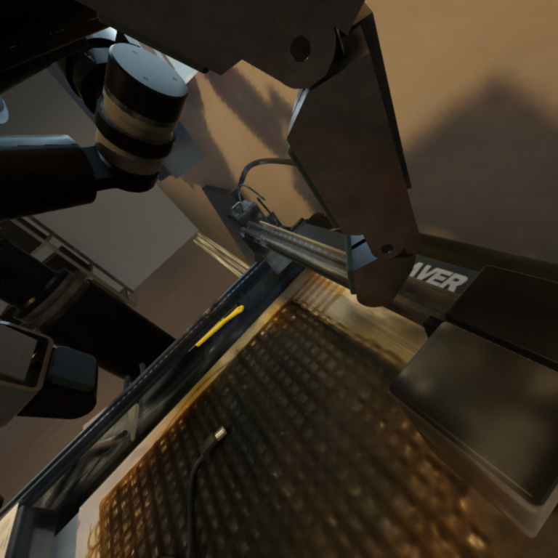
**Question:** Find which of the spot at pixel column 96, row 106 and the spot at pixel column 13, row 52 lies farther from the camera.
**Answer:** Of the spot at pixel column 96, row 106 and the spot at pixel column 13, row 52, the more remote from the camera is the spot at pixel column 96, row 106.

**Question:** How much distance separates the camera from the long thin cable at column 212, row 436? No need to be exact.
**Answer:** In camera coordinates, the long thin cable at column 212, row 436 has a depth of 33 cm.

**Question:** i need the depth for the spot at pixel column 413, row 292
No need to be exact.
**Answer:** Relative to the camera, the spot at pixel column 413, row 292 sits at a depth of 20 cm.

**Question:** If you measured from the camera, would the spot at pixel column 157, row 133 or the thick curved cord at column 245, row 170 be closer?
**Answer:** Of the spot at pixel column 157, row 133 and the thick curved cord at column 245, row 170, the one in front from the camera's view is the spot at pixel column 157, row 133.

